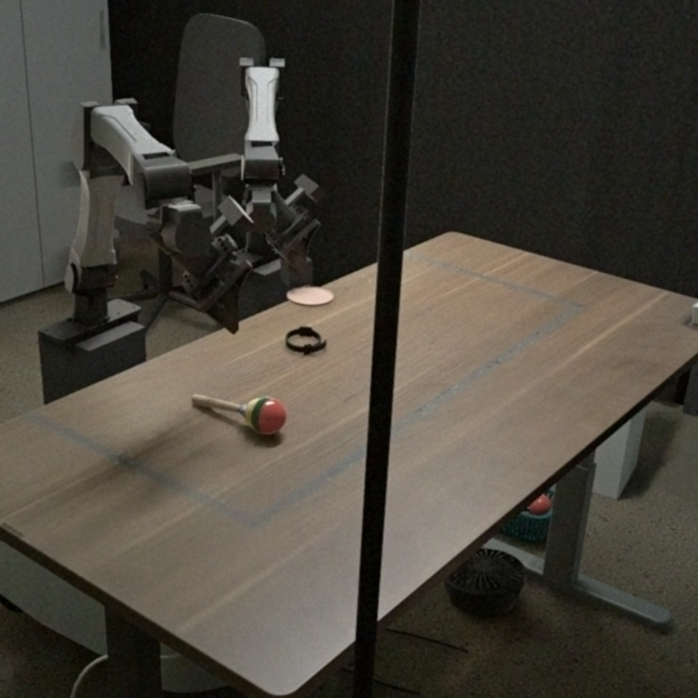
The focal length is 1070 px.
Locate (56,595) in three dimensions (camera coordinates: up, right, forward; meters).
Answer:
(-0.541, -0.640, 2.343)

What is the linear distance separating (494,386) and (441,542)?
1.594 feet

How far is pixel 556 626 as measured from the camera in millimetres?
2606

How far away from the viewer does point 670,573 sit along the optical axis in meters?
2.819

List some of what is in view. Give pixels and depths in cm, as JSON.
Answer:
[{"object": "pink round coaster", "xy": [317, 298], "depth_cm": 218.2}, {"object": "striped maraca", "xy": [272, 418], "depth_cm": 164.6}]

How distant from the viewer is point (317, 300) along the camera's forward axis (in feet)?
7.129

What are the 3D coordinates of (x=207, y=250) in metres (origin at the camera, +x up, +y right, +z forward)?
(0.148, -0.213, 1.609)

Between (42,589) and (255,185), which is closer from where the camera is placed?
(255,185)

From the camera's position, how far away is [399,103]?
0.891 m

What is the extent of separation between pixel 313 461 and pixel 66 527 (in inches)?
14.89

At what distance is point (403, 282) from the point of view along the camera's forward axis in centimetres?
229.6

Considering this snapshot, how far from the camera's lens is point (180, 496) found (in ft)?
4.962

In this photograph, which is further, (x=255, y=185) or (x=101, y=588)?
(x=255, y=185)

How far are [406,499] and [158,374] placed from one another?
0.548 metres

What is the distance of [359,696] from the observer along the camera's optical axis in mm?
1167

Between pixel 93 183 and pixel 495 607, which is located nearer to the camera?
pixel 93 183

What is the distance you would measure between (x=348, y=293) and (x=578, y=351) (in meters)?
0.497

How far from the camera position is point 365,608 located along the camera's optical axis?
1.115 m
